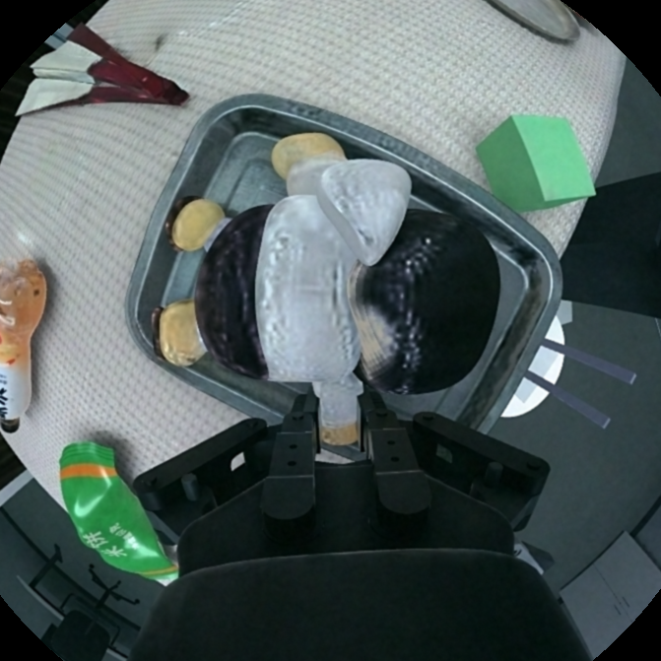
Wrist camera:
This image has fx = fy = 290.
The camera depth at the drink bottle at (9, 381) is 14 cm.
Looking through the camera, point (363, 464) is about 8 cm away.
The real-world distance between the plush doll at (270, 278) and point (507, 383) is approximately 15 cm.
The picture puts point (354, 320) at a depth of 10 cm.
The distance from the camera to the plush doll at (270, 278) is 10 cm.
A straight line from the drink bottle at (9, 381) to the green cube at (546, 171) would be 44 cm long.
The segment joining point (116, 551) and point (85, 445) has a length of 12 cm.
